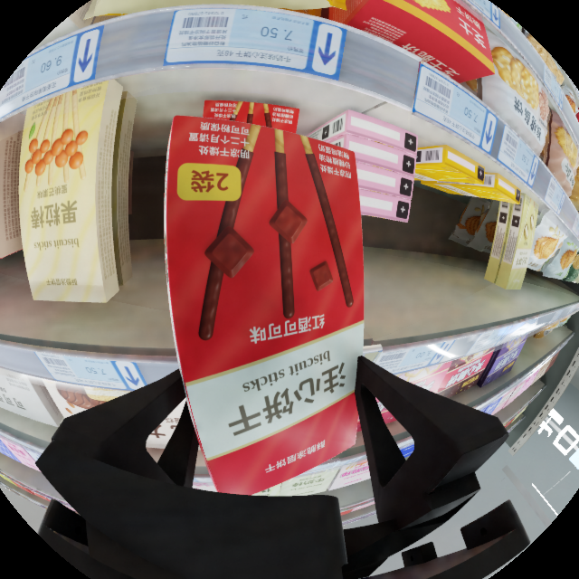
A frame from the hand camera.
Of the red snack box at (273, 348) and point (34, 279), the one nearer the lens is the red snack box at (273, 348).
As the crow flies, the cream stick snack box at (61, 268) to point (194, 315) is 5.6in.
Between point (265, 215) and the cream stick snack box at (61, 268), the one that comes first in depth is point (265, 215).
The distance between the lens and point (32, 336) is 4.2in.
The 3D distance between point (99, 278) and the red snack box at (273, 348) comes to 5.2in.
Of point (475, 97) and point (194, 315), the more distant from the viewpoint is point (475, 97).
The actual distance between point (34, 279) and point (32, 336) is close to 1.7in.
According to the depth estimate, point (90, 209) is 4.3in from the camera.
